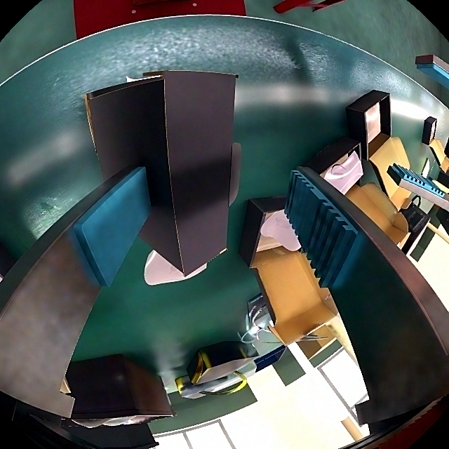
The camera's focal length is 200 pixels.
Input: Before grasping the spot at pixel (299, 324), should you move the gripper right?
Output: Yes
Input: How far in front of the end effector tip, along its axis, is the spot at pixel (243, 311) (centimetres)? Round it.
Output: 17
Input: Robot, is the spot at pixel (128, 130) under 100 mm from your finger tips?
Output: Yes
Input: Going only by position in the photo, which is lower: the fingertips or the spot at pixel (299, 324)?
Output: The spot at pixel (299, 324)
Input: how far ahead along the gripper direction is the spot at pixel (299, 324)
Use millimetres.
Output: 45
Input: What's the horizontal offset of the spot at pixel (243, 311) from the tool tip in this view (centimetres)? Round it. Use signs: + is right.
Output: 5
